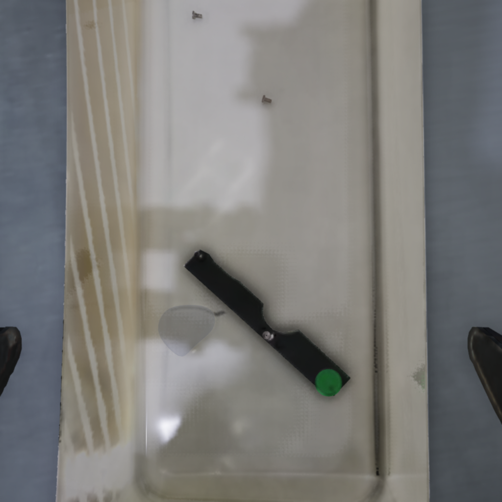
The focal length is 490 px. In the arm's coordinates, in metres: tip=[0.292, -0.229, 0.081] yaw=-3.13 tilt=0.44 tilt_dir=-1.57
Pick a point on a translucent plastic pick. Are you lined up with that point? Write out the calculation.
Translucent plastic pick: at (176, 320)
Where the gripper would land: (246, 293)
Gap right in the picture ≈ -0.023 m
Gap up in the picture ≈ -0.009 m
Picture right, in the arm's axes = (cos(yaw), sin(yaw)) = (cos(-3.13), sin(-3.13)) = (-1.000, -0.012)
Picture up, in the arm's axes = (-sin(yaw), cos(yaw)) = (0.012, -1.000)
Move = gap right × picture right + gap up × picture up = -0.023 × (-1.000, -0.012) + (-0.009) × (0.012, -1.000) = (0.023, 0.009) m
Target = tip + move = (0.292, -0.229) + (0.023, 0.009) = (0.315, -0.220) m
Length of the move = √(0.023² + 0.009²) = 0.025 m
Lined up (within 0.02 m)? 0.025 ≥ 0.02, so no
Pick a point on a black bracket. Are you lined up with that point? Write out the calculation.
Black bracket: at (308, 360)
Where the gripper would land: (246, 293)
Gap right in the picture ≈ 0.020 m
Gap up in the picture ≈ -0.021 m
Picture right, in the arm's axes = (cos(yaw), sin(yaw)) = (cos(-3.13), sin(-3.13)) = (-1.000, -0.012)
Picture up, in the arm's axes = (-sin(yaw), cos(yaw)) = (0.012, -1.000)
Move = gap right × picture right + gap up × picture up = 0.020 × (-1.000, -0.012) + (-0.021) × (0.012, -1.000) = (-0.020, 0.021) m
Target = tip + move = (0.292, -0.229) + (-0.020, 0.021) = (0.272, -0.208) m
Length of the move = √((-0.020)² + 0.021²) = 0.029 m
Lined up (within 0.02 m)? 0.029 ≥ 0.02, so no
